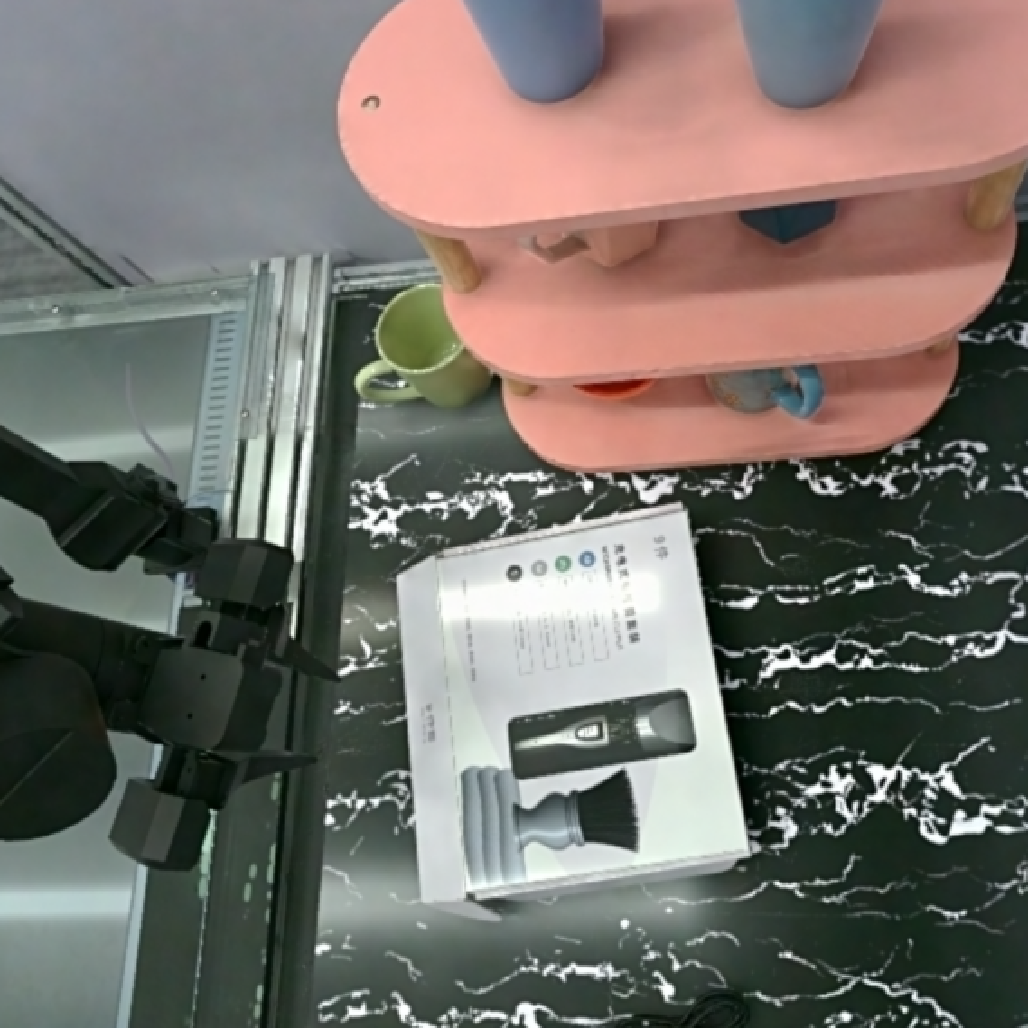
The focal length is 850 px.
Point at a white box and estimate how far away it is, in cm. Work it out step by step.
Pixel: (559, 799)
Edges: (523, 535), (588, 892)
Size in the image = √((588 − 523)² + (892 − 535)²) = 363 px
Physical size ≈ 28.1 cm
Depth = focal length × physical size ÷ size in the image = 850 × 28.1 ÷ 363 = 65.8 cm
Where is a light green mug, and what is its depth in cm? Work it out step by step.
Pixel: (403, 331)
Edges: (383, 311), (440, 406)
Size in the image = √((440 − 383)² + (406 − 311)²) = 111 px
Physical size ≈ 10.0 cm
Depth = focal length × physical size ÷ size in the image = 850 × 10.0 ÷ 111 = 76.6 cm
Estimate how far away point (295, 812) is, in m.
0.748
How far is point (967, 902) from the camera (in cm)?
63.4
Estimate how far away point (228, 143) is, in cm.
76.8
